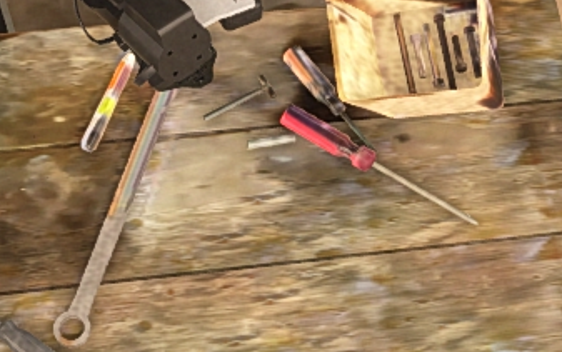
From the camera's viewpoint, the farther of point (180, 52) and point (422, 24) is point (422, 24).
Straight-line distance, the combination wrench at (137, 152) to point (422, 24): 0.35 meters.
The image puts point (466, 69) at a depth of 1.33 meters.
The estimated depth of the combination wrench at (137, 152) from the camera is 1.27 meters.
